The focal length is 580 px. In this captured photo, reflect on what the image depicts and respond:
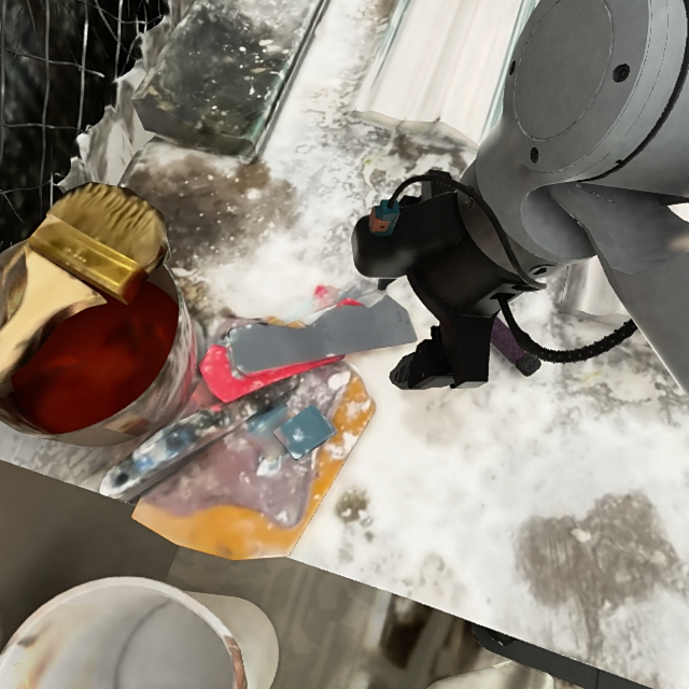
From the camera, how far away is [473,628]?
3.582 ft

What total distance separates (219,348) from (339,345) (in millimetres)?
101

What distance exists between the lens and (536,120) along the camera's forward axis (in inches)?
8.93

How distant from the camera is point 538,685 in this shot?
705mm

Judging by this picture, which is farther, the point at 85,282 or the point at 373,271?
the point at 85,282

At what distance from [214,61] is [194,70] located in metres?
0.03

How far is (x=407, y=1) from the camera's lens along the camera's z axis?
0.66 m

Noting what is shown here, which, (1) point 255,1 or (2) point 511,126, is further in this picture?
(1) point 255,1

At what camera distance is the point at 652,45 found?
185 mm

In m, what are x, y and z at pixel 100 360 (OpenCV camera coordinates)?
(-0.203, 0.013, 0.485)

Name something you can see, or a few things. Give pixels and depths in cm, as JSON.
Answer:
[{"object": "red scraper", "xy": [218, 375], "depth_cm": 47.7}, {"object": "paint brush", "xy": [92, 244], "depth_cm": 44.5}, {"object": "small blue block", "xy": [293, 435], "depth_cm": 46.4}, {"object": "paint-splattered knife", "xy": [143, 473], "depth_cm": 44.5}, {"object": "flat orange sheet", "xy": [251, 487], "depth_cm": 45.5}, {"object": "grey scraper", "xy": [255, 340], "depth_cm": 49.0}]

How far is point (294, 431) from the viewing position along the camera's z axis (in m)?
0.47

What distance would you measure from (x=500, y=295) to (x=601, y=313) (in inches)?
8.53

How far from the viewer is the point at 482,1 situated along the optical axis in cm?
64.1

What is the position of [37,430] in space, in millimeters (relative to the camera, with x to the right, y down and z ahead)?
(-229, 64, 435)

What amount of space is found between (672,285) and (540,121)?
0.08 m

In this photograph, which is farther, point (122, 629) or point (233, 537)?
point (122, 629)

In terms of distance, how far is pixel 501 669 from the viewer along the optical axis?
28.10 inches
